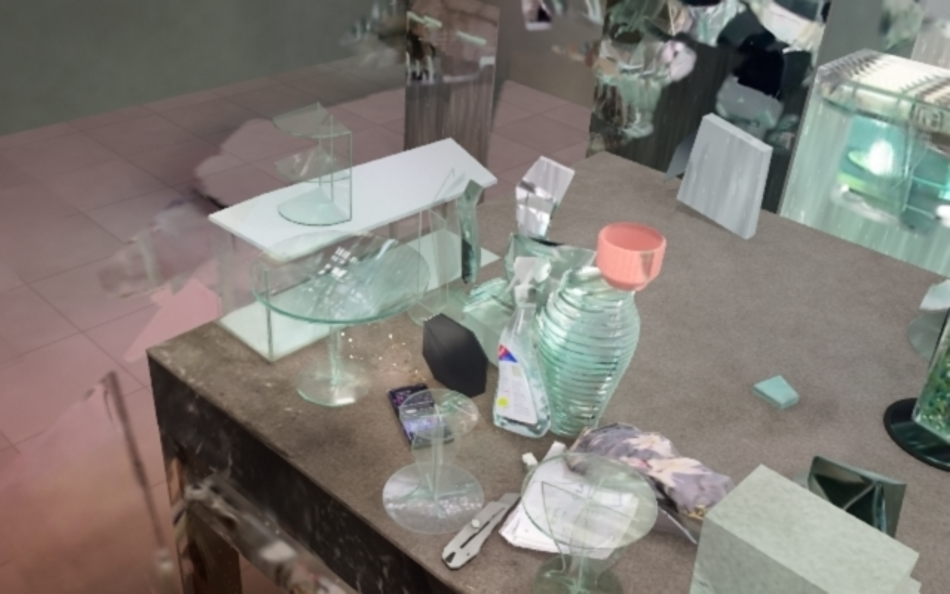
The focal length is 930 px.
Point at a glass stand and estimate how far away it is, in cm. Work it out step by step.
Position in the image: (590, 521)
Edge pixels: (533, 523), (654, 523)
Apparent size = 654 - 533 = 121 px
Actual size ~ 14.8 cm
Depth = focal length * actual size / apparent size = 930 * 14.8 / 121 = 113.8 cm
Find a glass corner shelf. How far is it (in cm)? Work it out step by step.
Position in the image: (322, 123)
Edge pixels: (312, 103), (312, 225)
Apparent size = 225 - 103 = 122 px
Actual size ~ 22.3 cm
Depth = focal length * actual size / apparent size = 930 * 22.3 / 122 = 170.0 cm
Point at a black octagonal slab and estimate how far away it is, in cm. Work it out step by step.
Position in the image: (459, 343)
Edge pixels: (434, 316), (474, 396)
Apparent size = sqrt((474 - 434)**2 + (396 - 316)**2) = 89 px
Actual size ~ 15.1 cm
Depth = focal length * actual size / apparent size = 930 * 15.1 / 89 = 157.8 cm
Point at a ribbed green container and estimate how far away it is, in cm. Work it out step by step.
Position in the image: (575, 318)
Edge pixels: (555, 433), (621, 222)
Apparent size = sqrt((621 - 555)**2 + (433 - 222)**2) = 221 px
Actual size ~ 35.7 cm
Depth = focal length * actual size / apparent size = 930 * 35.7 / 221 = 150.2 cm
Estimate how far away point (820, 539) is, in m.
0.950
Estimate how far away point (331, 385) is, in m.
1.571
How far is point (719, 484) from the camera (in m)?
1.313
